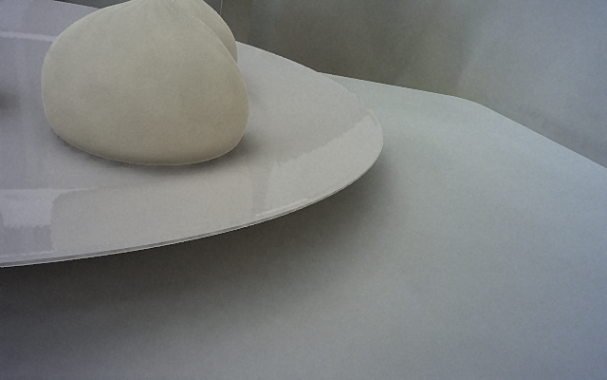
quick q: the white steamed baozi near (x=114, y=80) under 0.17m from the cam? -> Yes.
Say how much deeper the spot at (x=480, y=56) sits than the spot at (x=409, y=313). -> Around 0.380m.
Need depth of the spot at (x=407, y=67) from the camera. -> Around 0.655m.
If you measured from the camera, would the spot at (x=178, y=11) or the spot at (x=412, y=33) be closer? -> The spot at (x=178, y=11).
What is the distance between the spot at (x=412, y=33) and the spot at (x=597, y=146), measured point to point? -> Around 0.385m.
Find the distance between the spot at (x=597, y=146) and the camera. -> Around 0.342m.
